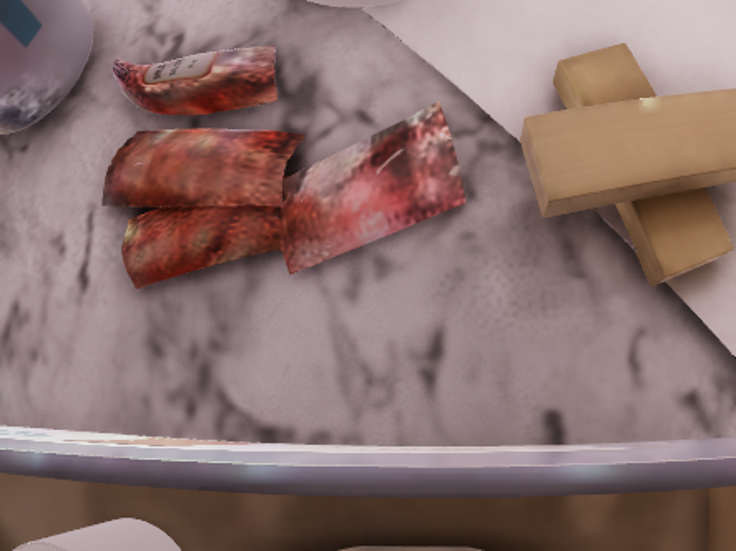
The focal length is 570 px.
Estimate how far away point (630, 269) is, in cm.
17.0
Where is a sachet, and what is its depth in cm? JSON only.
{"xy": [389, 181], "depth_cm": 16.7}
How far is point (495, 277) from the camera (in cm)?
17.0
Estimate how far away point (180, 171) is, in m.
0.164
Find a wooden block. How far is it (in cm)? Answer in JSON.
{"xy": [678, 233], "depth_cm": 15.4}
